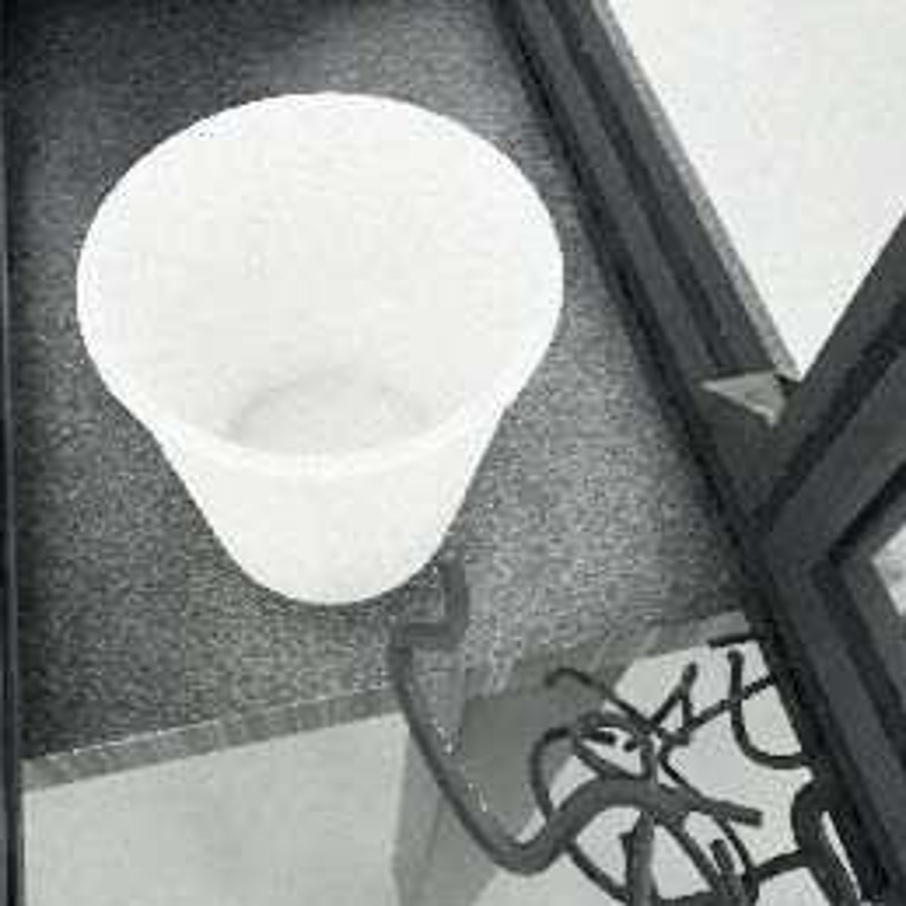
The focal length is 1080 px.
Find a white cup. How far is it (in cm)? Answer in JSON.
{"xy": [369, 274], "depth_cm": 22.0}
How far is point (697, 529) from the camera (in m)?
0.229
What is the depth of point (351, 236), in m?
0.214
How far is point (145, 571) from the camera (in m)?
0.230
